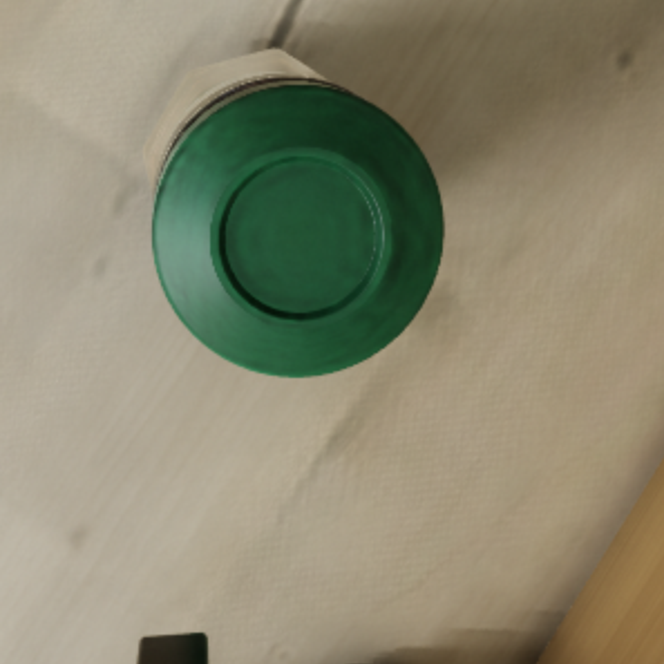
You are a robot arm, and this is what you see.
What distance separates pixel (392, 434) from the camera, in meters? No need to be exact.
Roughly 0.34 meters from the viewpoint.

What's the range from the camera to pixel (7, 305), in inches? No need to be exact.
I'd estimate 13 inches.

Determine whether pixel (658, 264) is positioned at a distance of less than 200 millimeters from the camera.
Nope

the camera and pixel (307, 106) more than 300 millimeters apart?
Nope

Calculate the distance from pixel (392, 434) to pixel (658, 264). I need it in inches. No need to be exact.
That's roughly 3 inches.

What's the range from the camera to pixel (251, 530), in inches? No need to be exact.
Approximately 13 inches.

